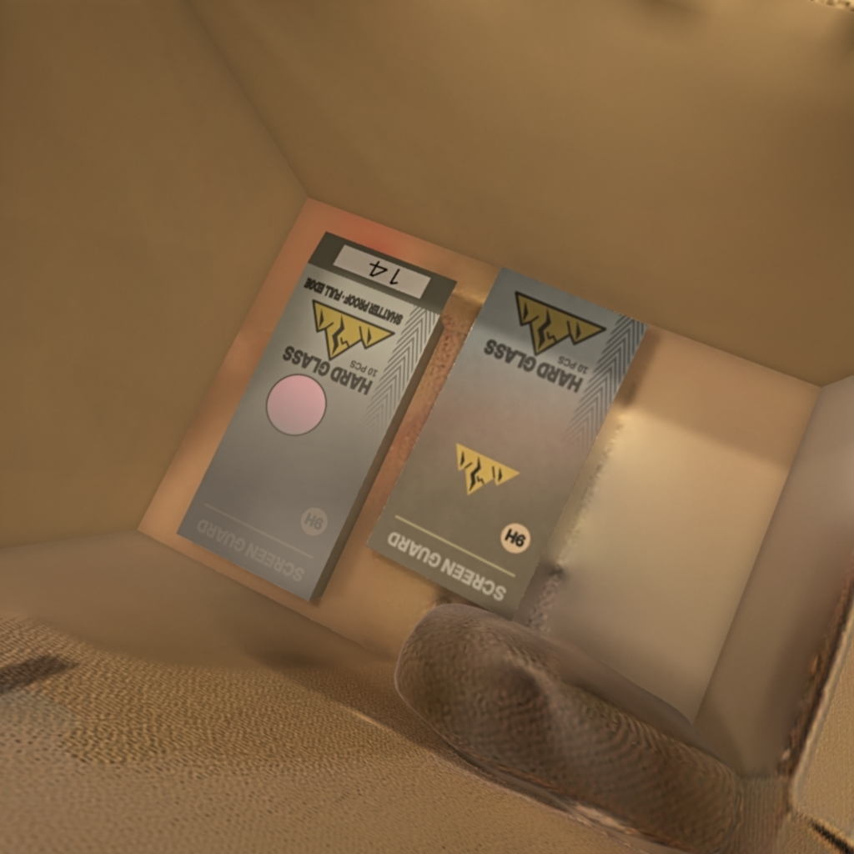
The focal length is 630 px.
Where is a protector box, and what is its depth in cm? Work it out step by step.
Position in the image: (474, 447)
Opposite edges: (438, 583), (572, 295)
Apparent span = sqrt((572 - 438)^2 + (583 - 295)^2) = 318 px
True span: about 18.3 cm
Distance = focal length * true span / apparent span = 630 * 18.3 / 318 = 36.3 cm
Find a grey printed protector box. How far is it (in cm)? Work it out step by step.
Position in the image: (307, 414)
Opposite edges: (246, 569), (396, 258)
Apparent span = sqrt((396 - 246)^2 + (569 - 258)^2) = 345 px
True span: about 20.8 cm
Distance = focal length * true span / apparent span = 630 * 20.8 / 345 = 38.0 cm
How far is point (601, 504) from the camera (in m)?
0.374
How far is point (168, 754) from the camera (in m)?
0.213
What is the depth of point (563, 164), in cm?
26.5
